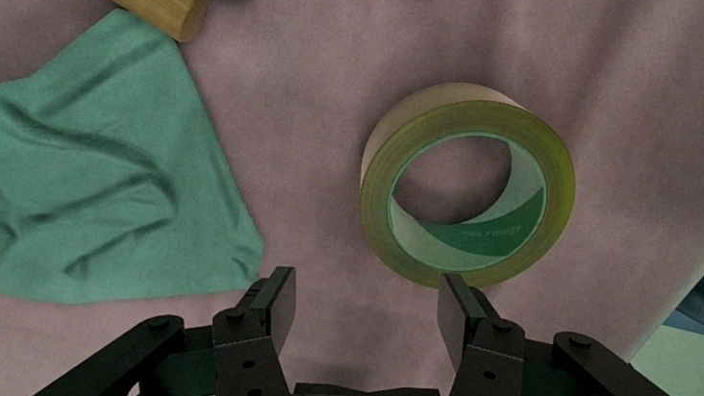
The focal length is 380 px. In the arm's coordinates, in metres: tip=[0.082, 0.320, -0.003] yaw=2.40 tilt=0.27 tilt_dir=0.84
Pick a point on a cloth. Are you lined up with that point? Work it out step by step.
Cloth: pixel (150, 194)
Spot straight below the gripper: (368, 222)
Offset right in the picture ≈ -0.133 m
Offset up in the picture ≈ -0.005 m, ignoring height (the point only appears above the landing spot because of the viewpoint)
Picture right, in the arm's axes = (cos(yaw), sin(yaw)) = (cos(2.40), sin(2.40)) = (-0.737, 0.675)
Picture up, in the arm's axes = (-sin(yaw), cos(yaw)) = (-0.675, -0.737)
Move = offset right · picture right + offset up · picture up = -0.133 · (-0.737, 0.675) + (-0.005) · (-0.675, -0.737) = (0.101, -0.086) m
Goal = tip + move = (0.082, 0.320) + (0.101, -0.086) = (0.183, 0.234) m
Distance to move = √(0.101² + (-0.086)²) = 0.133 m
Lined up (within 0.02 m)? 0.133 ≥ 0.02, so no
